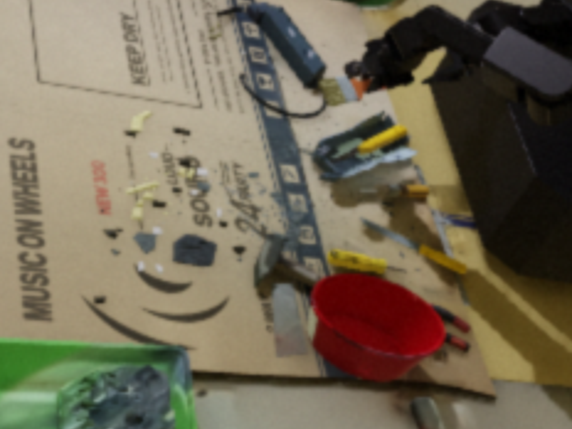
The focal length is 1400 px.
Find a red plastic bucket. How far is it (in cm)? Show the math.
Pixel: (395, 341)
Edge pixels: (311, 307), (437, 350)
Apparent size = √((437 − 311)² + (350 − 307)²) = 133 px
Real size ≈ 23.6 cm
Depth = focal length × real size ÷ apparent size = 1400 × 23.6 ÷ 133 = 248.4 cm
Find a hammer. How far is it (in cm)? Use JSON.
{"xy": [265, 262], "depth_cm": 247.6}
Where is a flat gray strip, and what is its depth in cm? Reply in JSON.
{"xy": [289, 341], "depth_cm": 241.0}
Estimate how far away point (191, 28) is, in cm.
292.4
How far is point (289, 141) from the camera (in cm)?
278.9
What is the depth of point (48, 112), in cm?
258.2
